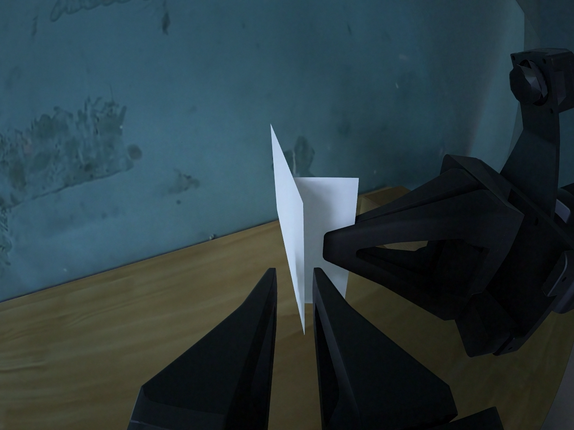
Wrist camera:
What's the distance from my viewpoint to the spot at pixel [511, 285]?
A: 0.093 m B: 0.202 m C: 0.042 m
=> A: 0.093 m
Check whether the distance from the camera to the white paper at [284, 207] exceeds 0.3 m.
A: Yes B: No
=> B: No
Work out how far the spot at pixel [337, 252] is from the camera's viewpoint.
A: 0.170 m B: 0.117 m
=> B: 0.117 m
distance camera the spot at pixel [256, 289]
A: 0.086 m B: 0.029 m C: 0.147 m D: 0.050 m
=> A: 0.086 m
